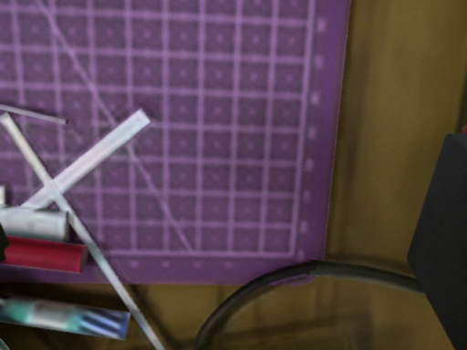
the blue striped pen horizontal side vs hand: left
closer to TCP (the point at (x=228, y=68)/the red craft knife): the point at (x=228, y=68)
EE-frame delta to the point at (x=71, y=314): left 45 millimeters, down 64 millimeters, forward 31 millimeters
